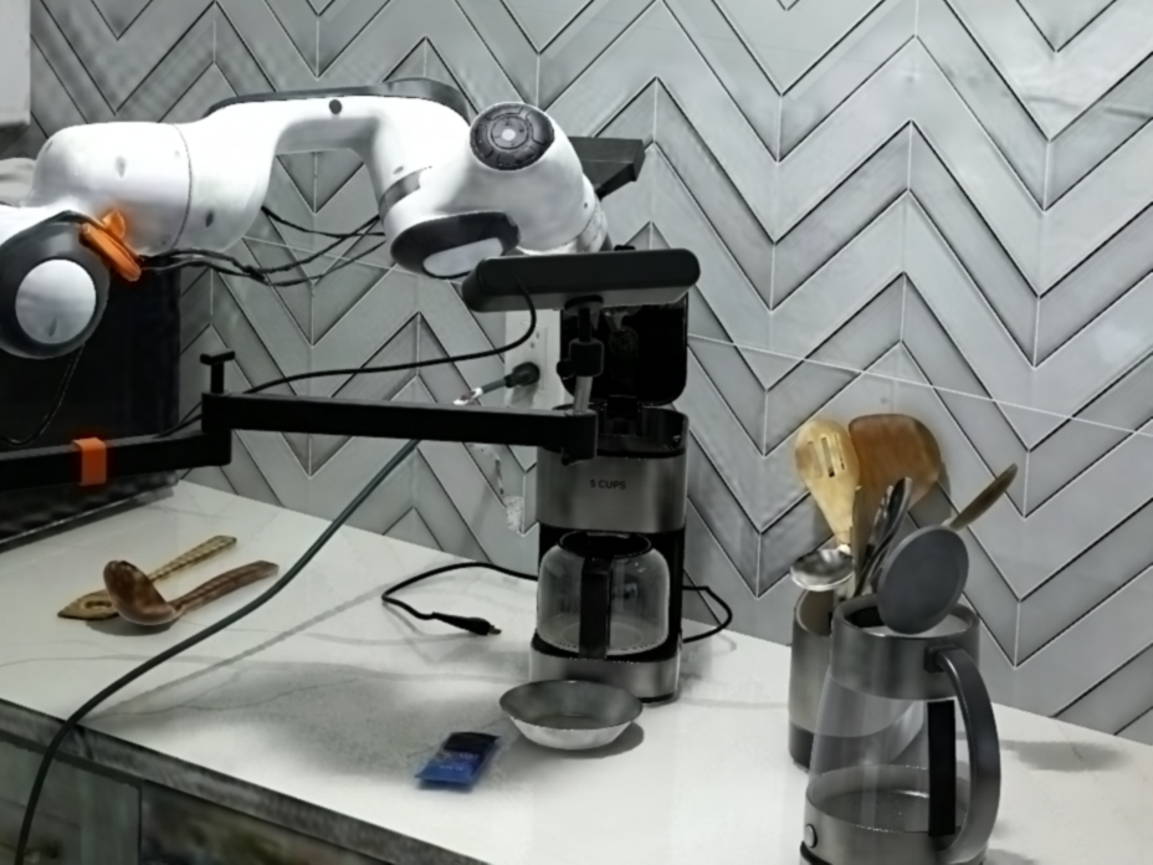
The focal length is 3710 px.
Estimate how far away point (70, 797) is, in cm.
347.2
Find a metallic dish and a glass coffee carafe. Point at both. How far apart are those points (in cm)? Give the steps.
Metallic dish: pixel (584, 713), depth: about 347.8 cm
Glass coffee carafe: pixel (610, 571), depth: about 347.5 cm
Offset across the image: about 13.6 cm
Depth offset = 347.8 - 347.5 = 0.3 cm
Total distance = sqrt(offset across the image^2 + depth offset^2) = sqrt(13.6^2 + 0.3^2) = 13.6 cm
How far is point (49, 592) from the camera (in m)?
3.793
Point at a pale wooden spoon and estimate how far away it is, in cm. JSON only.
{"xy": [838, 517], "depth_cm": 351.6}
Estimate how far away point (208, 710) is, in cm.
347.1
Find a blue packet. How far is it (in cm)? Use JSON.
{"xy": [475, 747], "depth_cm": 336.1}
